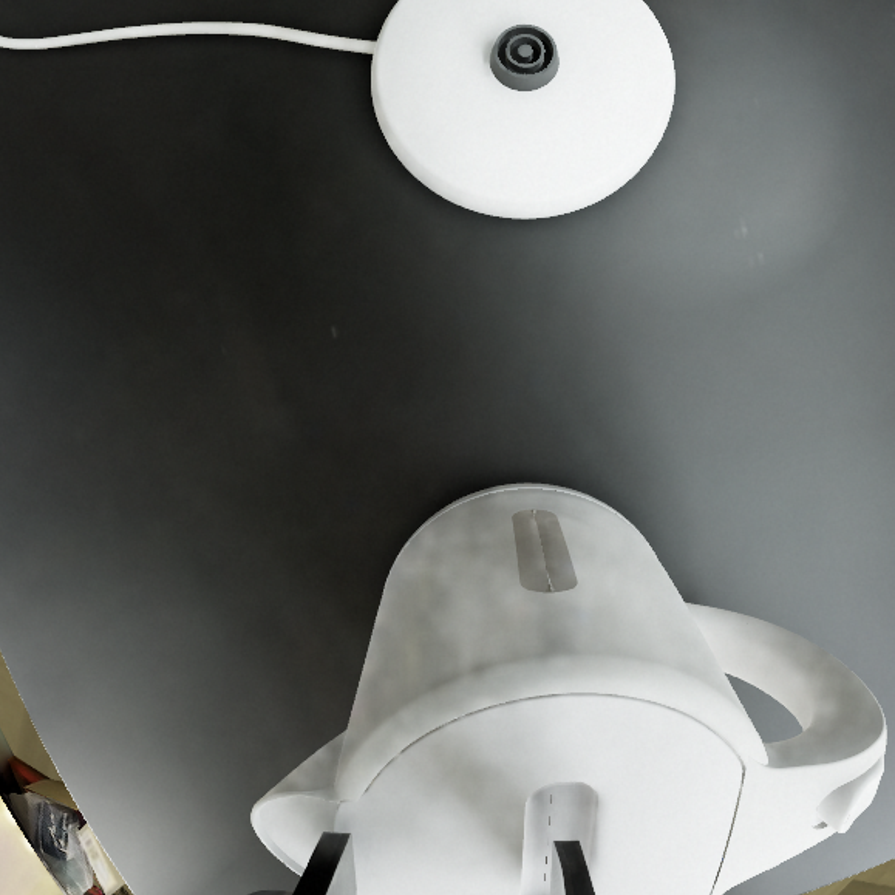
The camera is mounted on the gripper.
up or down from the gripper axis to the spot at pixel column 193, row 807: Down.
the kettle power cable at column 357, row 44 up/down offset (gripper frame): Up by 12 inches.
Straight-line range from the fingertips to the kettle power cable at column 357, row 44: 12 inches.
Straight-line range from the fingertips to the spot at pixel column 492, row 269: 9 inches.
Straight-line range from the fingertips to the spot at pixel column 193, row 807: 11 inches.
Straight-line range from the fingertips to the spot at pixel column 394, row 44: 12 inches.
